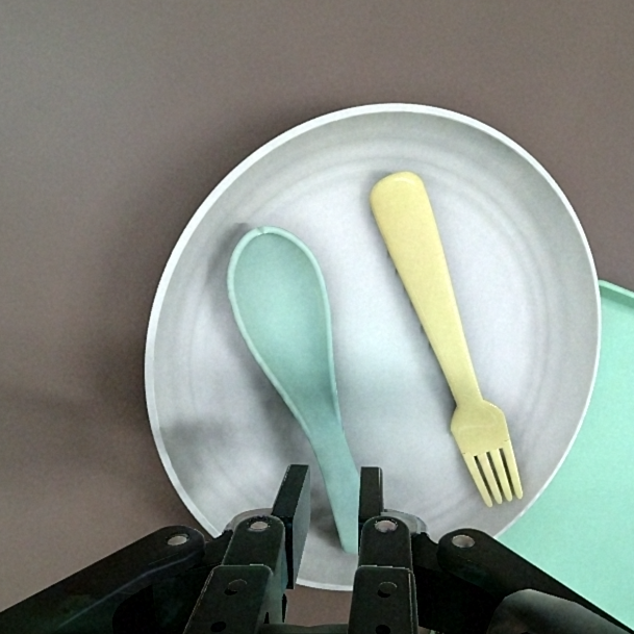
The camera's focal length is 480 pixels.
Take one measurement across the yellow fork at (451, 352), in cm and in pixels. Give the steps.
True size ≈ 13.4 cm
Opposite edges: (390, 174), (486, 451)
Size in the image = sqrt((486 - 390)^2 + (451 - 174)^2) = 293 px
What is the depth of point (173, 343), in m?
0.172
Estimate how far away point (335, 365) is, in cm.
20.7
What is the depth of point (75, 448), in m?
0.181
